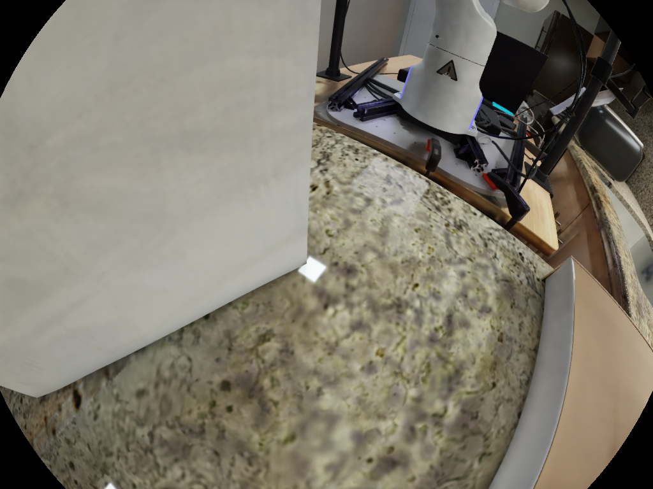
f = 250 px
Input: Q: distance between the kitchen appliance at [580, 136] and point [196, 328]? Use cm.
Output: 112.6
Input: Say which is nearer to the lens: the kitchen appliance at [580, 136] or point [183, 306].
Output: point [183, 306]
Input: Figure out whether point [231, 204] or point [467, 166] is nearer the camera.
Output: point [231, 204]
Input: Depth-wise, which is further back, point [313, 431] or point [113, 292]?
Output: point [313, 431]
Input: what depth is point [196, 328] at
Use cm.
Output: 11.6
